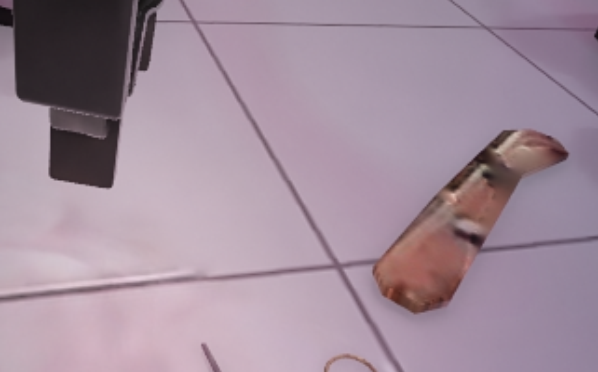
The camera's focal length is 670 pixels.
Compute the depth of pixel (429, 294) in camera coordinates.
0.340 metres
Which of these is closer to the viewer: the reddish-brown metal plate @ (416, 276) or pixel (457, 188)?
the reddish-brown metal plate @ (416, 276)
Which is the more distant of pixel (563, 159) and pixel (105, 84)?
pixel (563, 159)
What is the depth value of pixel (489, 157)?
0.465 metres
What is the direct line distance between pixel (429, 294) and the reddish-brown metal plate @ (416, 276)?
0.013 metres
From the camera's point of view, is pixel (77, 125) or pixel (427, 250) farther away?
pixel (427, 250)
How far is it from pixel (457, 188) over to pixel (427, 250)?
0.071 metres
